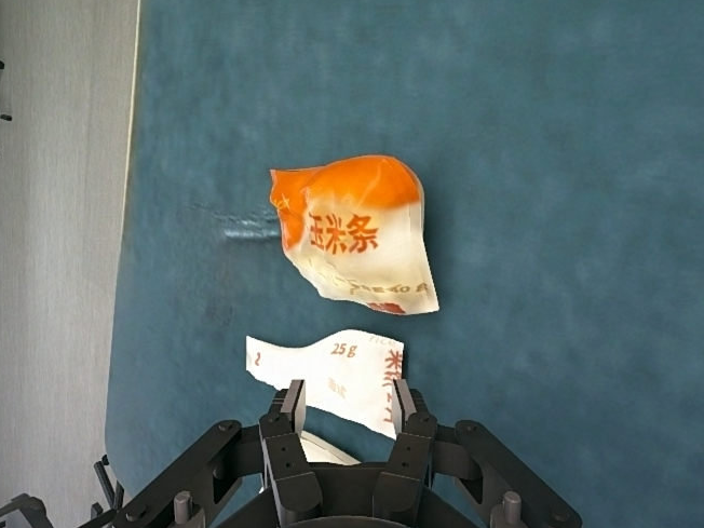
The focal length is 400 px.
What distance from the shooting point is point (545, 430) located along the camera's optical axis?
0.714 feet

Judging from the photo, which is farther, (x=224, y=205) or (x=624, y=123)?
(x=224, y=205)

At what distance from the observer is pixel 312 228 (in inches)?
8.46

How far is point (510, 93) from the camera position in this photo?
0.210 m

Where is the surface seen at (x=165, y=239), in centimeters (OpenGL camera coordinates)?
(-19.2, 2.7, -40.8)

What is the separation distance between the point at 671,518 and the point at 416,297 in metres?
0.154

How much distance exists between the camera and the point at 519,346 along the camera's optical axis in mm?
221

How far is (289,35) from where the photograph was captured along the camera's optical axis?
11.45 inches

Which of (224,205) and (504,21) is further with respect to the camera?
(224,205)

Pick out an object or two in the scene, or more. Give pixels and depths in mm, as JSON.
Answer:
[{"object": "orange-white snack bag", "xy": [352, 219], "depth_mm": 194}]

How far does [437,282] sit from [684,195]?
0.404ft

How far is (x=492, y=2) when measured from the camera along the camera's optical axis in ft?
0.691

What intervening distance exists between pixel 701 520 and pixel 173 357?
41.8 cm

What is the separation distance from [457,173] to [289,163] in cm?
13.3

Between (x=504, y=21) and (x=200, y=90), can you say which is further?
(x=200, y=90)

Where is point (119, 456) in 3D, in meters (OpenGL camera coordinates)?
(-0.296, -0.243, -0.512)

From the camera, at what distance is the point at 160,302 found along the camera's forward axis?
0.425 m

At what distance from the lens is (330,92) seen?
0.275 m
